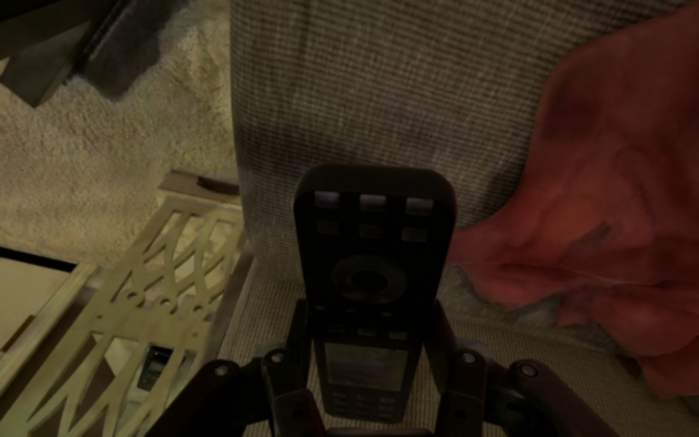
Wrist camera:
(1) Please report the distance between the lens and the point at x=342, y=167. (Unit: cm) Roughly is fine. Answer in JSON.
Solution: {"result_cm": 12}
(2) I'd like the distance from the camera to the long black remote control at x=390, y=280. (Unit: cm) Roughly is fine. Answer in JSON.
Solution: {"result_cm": 14}
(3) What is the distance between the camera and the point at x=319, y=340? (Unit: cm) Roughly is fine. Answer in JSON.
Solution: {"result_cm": 18}
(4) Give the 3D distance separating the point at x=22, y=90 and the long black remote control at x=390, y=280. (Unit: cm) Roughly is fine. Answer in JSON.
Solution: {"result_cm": 86}
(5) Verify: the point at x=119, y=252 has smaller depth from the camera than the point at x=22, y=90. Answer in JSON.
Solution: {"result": false}
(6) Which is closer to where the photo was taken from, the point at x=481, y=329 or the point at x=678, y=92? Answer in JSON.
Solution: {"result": "point at x=678, y=92"}
